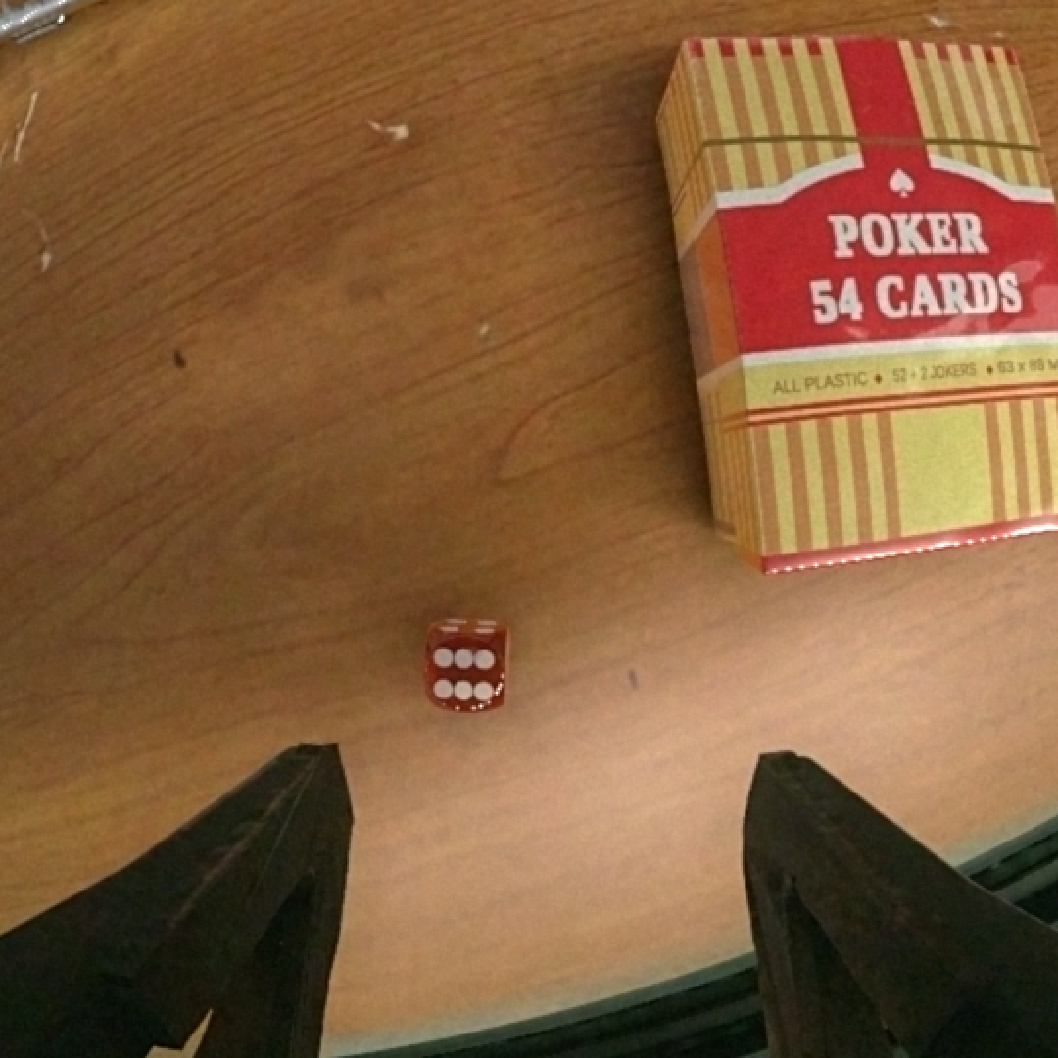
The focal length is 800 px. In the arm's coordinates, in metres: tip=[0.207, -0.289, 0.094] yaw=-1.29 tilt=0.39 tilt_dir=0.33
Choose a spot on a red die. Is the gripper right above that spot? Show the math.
Red die: pixel (469, 671)
Where the gripper would land: (555, 653)
Gap right in the image ≈ -0.016 m
Gap up in the image ≈ -0.001 m
Image right, in the arm's axes = (cos(yaw), sin(yaw)) = (cos(-1.29), sin(-1.29)) = (0.277, -0.961)
Image up, in the arm's axes = (-sin(yaw), cos(yaw)) = (0.961, 0.277)
Move = gap right × image right + gap up × image up = -0.016 × (0.277, -0.961) + (-0.001) × (0.961, 0.277) = (-0.005, 0.015) m
Goal = tip + move = (0.207, -0.289) + (-0.005, 0.015) = (0.202, -0.274) m
Length of the move = √((-0.005)² + 0.015²) = 0.016 m
Lined up (within 0.02 m)? 0.016 < 0.02, so yes
